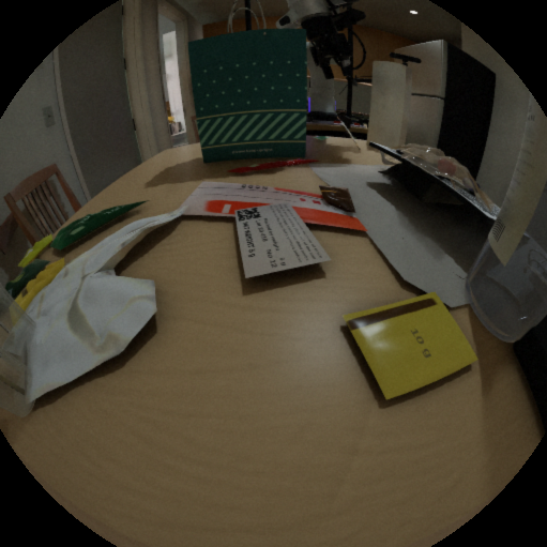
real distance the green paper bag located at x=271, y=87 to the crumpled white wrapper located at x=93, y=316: 416 millimeters
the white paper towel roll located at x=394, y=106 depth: 407 millimeters
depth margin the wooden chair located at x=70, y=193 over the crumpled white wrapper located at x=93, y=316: 538 millimeters
